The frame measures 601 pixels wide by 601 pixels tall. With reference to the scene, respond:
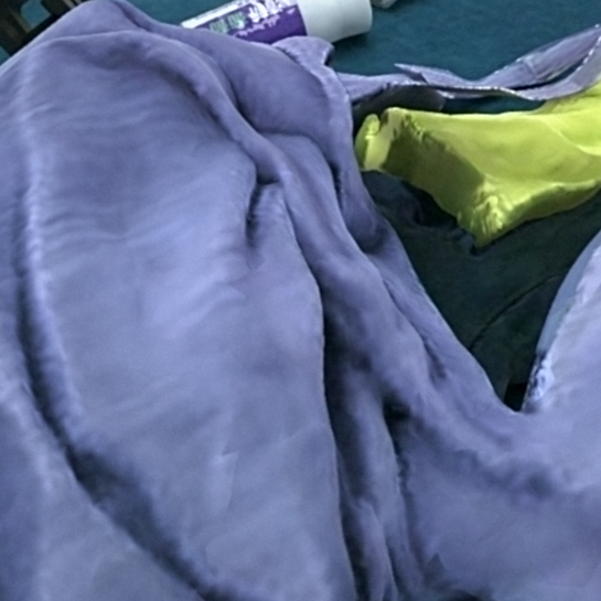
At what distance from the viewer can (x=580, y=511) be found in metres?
0.103

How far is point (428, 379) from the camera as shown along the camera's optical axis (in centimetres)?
11.5

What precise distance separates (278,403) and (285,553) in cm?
1.9

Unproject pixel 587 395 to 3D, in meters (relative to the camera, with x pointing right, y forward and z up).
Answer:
(0.044, 0.105, -0.014)

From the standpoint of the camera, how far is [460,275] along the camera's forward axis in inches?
6.04

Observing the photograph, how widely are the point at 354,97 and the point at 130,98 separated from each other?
113 millimetres

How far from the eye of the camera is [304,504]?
0.310 feet

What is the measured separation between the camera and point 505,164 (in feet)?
0.507

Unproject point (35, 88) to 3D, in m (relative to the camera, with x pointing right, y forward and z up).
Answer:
(-0.045, 0.120, 0.037)

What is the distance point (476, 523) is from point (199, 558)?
1.72 inches

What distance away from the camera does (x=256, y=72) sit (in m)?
0.148

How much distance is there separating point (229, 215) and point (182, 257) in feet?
0.034

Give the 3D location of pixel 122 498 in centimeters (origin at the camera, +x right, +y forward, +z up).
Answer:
(-2.2, 9.3, -2.5)

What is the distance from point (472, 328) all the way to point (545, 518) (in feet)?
0.173

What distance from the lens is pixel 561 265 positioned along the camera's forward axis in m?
0.155

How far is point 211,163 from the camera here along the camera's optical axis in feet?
0.384

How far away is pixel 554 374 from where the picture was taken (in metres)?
0.110
